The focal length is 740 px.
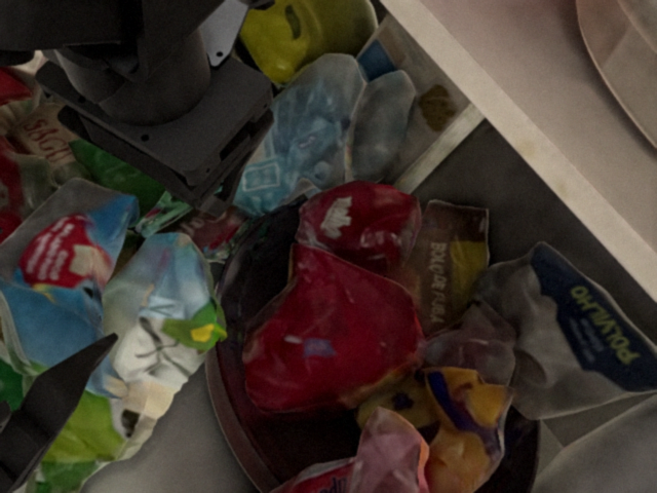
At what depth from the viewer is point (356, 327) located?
0.552 metres

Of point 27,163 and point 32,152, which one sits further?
point 32,152

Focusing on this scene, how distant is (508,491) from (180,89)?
0.445 metres

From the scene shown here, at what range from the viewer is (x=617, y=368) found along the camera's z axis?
585mm

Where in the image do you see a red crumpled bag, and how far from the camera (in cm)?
(358,349), 55.4 cm

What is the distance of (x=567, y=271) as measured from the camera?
0.592 m

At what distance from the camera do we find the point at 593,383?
23.97 inches

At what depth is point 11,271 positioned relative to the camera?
1.150 ft

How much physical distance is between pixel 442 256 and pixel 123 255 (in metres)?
0.298

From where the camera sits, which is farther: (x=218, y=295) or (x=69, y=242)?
(x=218, y=295)

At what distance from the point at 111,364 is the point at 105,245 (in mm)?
83

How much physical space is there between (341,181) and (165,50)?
33.8 centimetres

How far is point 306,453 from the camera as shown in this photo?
1.850 feet

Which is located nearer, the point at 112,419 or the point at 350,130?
the point at 112,419

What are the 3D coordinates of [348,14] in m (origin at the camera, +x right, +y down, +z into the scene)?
(0.018, -0.211, 0.675)

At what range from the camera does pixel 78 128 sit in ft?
1.259

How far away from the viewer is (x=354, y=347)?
0.552m

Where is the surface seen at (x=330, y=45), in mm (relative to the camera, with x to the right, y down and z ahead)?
(1, -181, 666)
